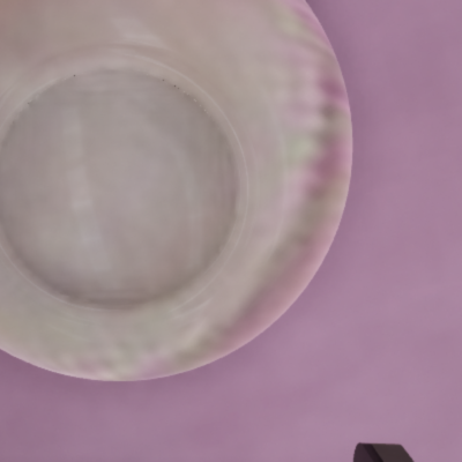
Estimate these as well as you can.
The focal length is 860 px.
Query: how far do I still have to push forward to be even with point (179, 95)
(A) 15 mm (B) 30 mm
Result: B
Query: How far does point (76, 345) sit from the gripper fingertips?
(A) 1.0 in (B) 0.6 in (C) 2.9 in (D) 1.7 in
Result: D
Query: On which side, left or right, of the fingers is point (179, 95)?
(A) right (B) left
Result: A
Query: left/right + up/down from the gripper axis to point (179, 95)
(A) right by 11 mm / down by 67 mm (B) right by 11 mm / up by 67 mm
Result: B
